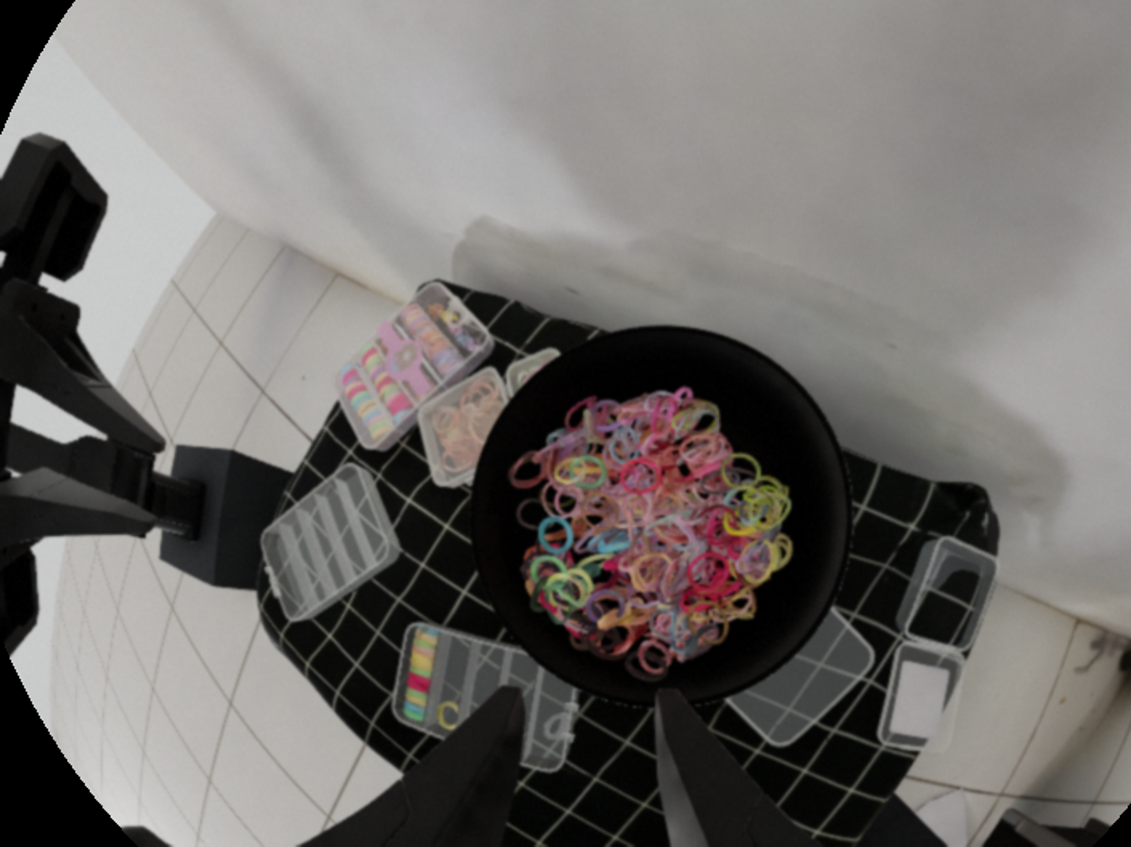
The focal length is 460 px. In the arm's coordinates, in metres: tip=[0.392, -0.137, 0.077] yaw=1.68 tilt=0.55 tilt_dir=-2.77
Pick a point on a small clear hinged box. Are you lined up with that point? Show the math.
Small clear hinged box: pixel (928, 697)
Going straight down, the gripper lands at: (652, 620)
Gap right in the image ≈ 0.165 m
Gap up in the image ≈ -0.066 m
Image right, in the arm's axes = (cos(yaw), sin(yaw)) = (cos(1.68), sin(1.68)) = (-0.109, 0.994)
Image up, in the arm's axes = (-sin(yaw), cos(yaw)) = (-0.994, -0.109)
Move = gap right × image right + gap up × image up = 0.165 × (-0.109, 0.994) + (-0.066) × (-0.994, -0.109) = (0.048, 0.171) m
Goal = tip + move = (0.392, -0.137) + (0.048, 0.171) = (0.440, 0.034) m
Length of the move = √(0.048² + 0.171²) = 0.178 m
Lined up (within 0.02 m)? 0.178 ≥ 0.02, so no
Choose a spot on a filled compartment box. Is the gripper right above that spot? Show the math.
Filled compartment box: pixel (442, 356)
Going straight down, the gripper lands at: (652, 620)
Gap right in the image ≈ -0.142 m
Gap up in the image ≈ 0.166 m
Image right, in the arm's axes = (cos(yaw), sin(yaw)) = (cos(1.68), sin(1.68)) = (-0.109, 0.994)
Image up, in the arm's axes = (-sin(yaw), cos(yaw)) = (-0.994, -0.109)
Move = gap right × image right + gap up × image up = -0.142 × (-0.109, 0.994) + 0.166 × (-0.994, -0.109) = (-0.150, -0.159) m
Goal = tip + move = (0.392, -0.137) + (-0.150, -0.159) = (0.242, -0.296) m
Length of the move = √((-0.150)² + (-0.159)²) = 0.219 m
Lined up (within 0.02 m)? 0.219 ≥ 0.02, so no
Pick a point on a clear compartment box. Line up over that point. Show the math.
Clear compartment box: pixel (308, 537)
Going straight down, the gripper lands at: (652, 620)
Gap right in the image ≈ -0.252 m
Gap up in the image ≈ 0.032 m
Image right, in the arm's axes = (cos(yaw), sin(yaw)) = (cos(1.68), sin(1.68)) = (-0.109, 0.994)
Image up, in the arm's axes = (-sin(yaw), cos(yaw)) = (-0.994, -0.109)
Move = gap right × image right + gap up × image up = -0.252 × (-0.109, 0.994) + 0.032 × (-0.994, -0.109) = (-0.004, -0.254) m
Goal = tip + move = (0.392, -0.137) + (-0.004, -0.254) = (0.388, -0.391) m
Length of the move = √((-0.004)² + (-0.254)²) = 0.254 m
Lined up before the move (within 0.02 m)? 0.254 ≥ 0.02, so no
